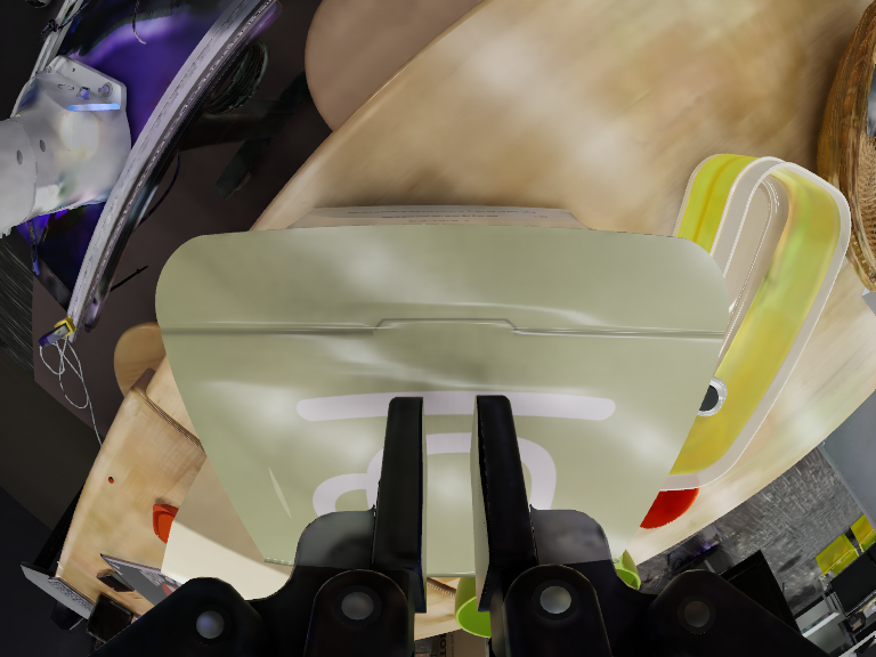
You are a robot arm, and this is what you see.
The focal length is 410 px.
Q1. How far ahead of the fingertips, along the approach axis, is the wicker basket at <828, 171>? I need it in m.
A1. 0.133 m.

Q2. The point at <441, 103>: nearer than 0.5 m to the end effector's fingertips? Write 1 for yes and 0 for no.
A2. 1

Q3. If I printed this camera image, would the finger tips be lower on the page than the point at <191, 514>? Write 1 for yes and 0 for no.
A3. 0.

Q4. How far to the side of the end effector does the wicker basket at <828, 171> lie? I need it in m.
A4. 0.257 m to the right.

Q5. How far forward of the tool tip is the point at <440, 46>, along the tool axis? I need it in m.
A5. 0.176 m.

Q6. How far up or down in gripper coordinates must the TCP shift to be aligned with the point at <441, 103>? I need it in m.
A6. 0.070 m up.

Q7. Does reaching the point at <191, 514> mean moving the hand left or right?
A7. Left.

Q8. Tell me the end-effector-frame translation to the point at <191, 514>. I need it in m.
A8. 0.195 m to the left, 0.191 m down, 0.086 m forward.

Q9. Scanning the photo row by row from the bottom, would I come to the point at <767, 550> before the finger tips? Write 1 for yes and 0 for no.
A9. 1.

